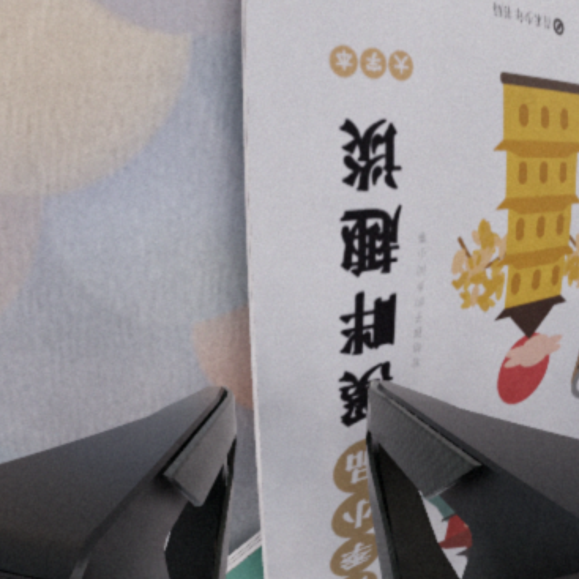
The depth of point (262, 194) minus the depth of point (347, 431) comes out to -2.7 centimetres.
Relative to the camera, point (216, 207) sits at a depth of 12.1 centimetres.
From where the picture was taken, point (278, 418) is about 13.1 centimetres away.
